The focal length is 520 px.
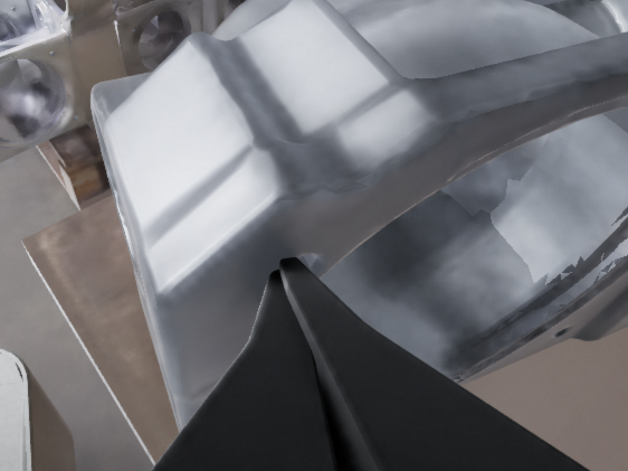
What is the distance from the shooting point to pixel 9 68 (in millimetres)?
816

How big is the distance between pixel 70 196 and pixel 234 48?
90.5cm

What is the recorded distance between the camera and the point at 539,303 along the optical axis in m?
0.234

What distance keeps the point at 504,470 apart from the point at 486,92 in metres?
0.065

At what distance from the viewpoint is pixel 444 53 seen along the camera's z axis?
0.121 m

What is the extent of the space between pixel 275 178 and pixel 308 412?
0.041 meters

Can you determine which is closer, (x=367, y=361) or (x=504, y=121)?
(x=367, y=361)

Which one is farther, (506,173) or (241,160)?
(506,173)

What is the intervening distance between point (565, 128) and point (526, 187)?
0.034 metres

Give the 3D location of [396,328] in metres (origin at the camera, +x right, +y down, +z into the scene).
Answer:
(0.035, 0.040, 0.246)

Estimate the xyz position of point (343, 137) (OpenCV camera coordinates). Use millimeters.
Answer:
(5, -17, 92)

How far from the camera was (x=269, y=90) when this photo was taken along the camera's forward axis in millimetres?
103

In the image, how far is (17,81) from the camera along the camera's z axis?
0.829 meters

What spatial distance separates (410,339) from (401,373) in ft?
0.636

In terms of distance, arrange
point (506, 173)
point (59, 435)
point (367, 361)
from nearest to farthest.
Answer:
point (367, 361)
point (506, 173)
point (59, 435)

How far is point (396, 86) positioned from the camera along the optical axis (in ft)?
0.304

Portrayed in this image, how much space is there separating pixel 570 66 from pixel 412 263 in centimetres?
16.4

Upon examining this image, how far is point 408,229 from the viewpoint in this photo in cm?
25.7

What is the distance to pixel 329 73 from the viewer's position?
0.100 m

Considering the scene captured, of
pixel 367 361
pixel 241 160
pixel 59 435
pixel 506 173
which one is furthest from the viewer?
pixel 59 435

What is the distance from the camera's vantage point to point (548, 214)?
22.6 centimetres

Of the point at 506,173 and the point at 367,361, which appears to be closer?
the point at 367,361

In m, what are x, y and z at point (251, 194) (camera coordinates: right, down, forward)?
(-0.010, -0.007, 0.084)
